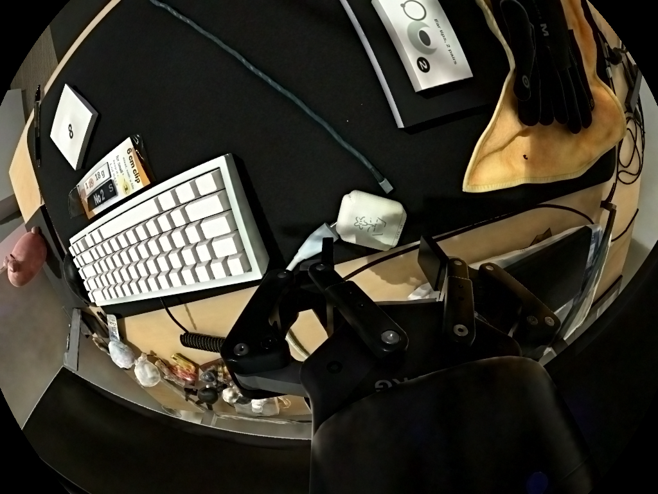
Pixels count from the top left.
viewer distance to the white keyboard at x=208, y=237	20 cm
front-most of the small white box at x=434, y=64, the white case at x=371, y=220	The small white box
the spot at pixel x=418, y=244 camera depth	24 cm
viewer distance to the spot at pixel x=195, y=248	21 cm
